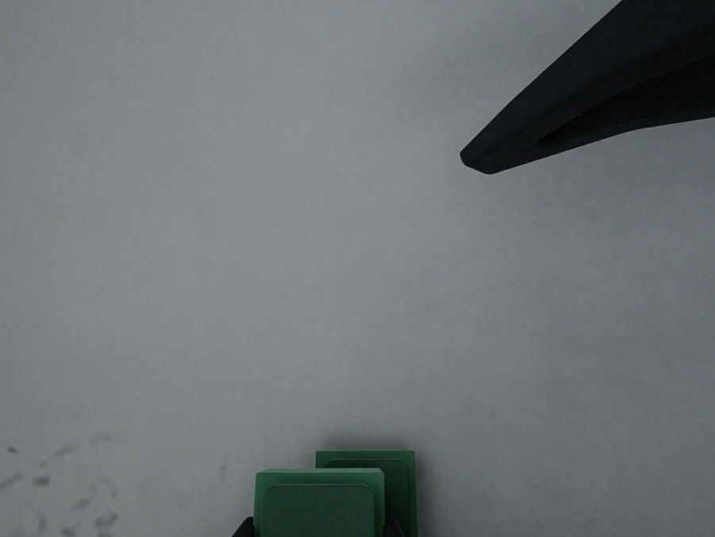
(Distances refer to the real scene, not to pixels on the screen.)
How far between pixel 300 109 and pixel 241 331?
0.331 ft

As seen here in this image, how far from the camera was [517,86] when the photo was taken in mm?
226

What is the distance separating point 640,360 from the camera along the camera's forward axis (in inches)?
7.43

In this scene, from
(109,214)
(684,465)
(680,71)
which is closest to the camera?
(680,71)

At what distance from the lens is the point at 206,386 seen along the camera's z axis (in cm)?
18.6

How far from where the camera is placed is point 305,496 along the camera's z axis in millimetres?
118

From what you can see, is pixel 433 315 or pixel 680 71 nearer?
pixel 680 71

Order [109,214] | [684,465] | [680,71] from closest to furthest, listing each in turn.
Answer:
[680,71]
[684,465]
[109,214]

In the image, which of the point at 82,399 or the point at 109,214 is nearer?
the point at 82,399

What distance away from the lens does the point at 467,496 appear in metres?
0.174

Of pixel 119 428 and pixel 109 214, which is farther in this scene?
pixel 109 214

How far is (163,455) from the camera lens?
17.8 cm

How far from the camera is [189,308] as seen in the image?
0.195 m

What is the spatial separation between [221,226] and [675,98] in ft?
0.520

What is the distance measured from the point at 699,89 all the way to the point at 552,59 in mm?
141

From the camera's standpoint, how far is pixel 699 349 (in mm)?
190

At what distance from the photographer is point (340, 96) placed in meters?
0.225

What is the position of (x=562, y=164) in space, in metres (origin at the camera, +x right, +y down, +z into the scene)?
(0.086, -0.044, 0.214)

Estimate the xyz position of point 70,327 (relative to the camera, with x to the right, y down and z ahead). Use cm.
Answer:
(-11.0, 2.3, 19.3)

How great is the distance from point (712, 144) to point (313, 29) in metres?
0.183

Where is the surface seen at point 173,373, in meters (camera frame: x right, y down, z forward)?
(-0.068, 0.039, 0.187)

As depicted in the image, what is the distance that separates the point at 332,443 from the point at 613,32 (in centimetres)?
14.9

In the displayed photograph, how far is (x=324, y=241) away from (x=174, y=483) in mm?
103
